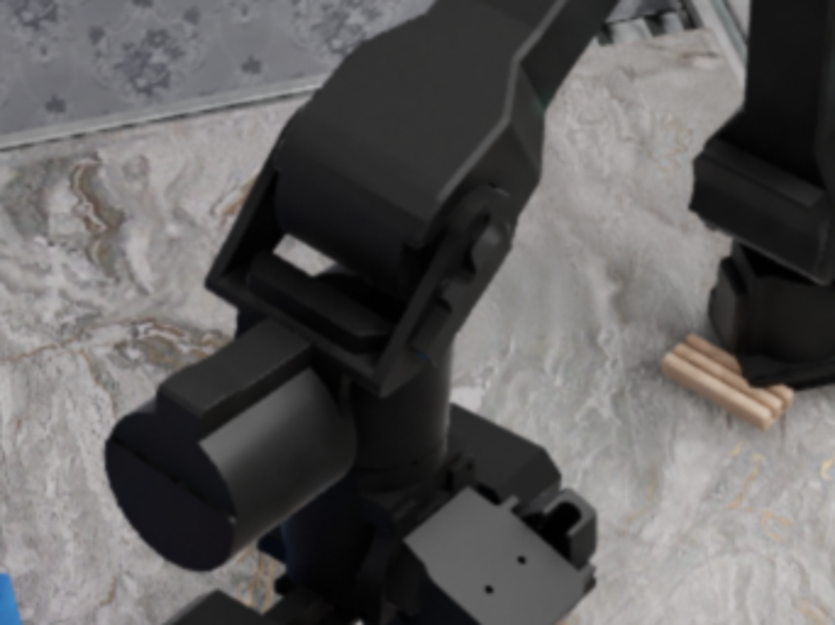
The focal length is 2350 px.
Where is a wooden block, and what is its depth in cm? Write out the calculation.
Position in the image: (692, 360)
Edge pixels: (673, 350), (781, 413)
Apparent size = sqrt((781 - 673)**2 + (413 - 350)**2) = 125 px
True size ~ 6.0 cm
Depth = focal length * true size / apparent size = 2350 * 6.0 / 125 = 112.8 cm
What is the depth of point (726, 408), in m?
1.115
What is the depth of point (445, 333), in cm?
74.1
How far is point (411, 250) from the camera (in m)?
0.735
